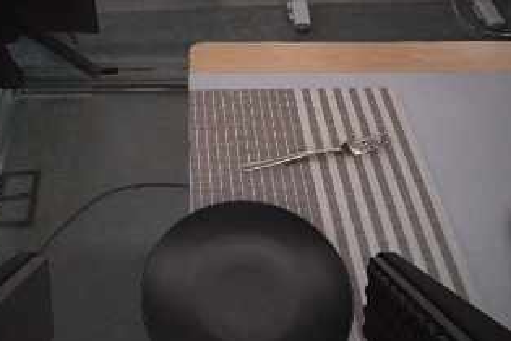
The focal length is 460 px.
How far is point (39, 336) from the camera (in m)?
0.101
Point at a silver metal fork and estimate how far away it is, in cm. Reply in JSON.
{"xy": [346, 146], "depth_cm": 59.0}
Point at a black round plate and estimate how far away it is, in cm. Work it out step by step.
Pixel: (203, 283)
Edges: (141, 301), (353, 301)
Apparent size = 353 - 141 = 212 px
Actual size: about 20.6 cm
Distance from the camera = focal length * actual size / apparent size = 460 * 20.6 / 212 = 44.7 cm
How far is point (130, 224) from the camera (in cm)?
124.0
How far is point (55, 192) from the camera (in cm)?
129.6
